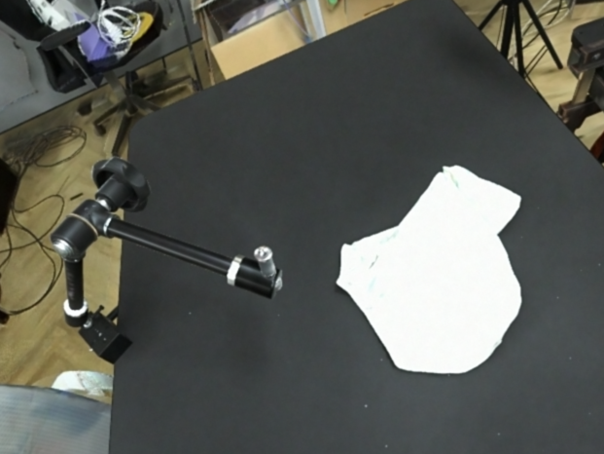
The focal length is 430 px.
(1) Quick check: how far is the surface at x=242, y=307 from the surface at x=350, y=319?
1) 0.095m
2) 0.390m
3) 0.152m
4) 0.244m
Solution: 3)
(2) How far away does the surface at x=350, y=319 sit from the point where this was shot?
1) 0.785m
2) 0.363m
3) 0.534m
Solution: 3)
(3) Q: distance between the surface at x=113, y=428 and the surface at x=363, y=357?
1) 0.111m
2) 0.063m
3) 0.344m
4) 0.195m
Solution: 3)
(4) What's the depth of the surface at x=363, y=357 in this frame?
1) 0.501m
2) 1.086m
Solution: 1)
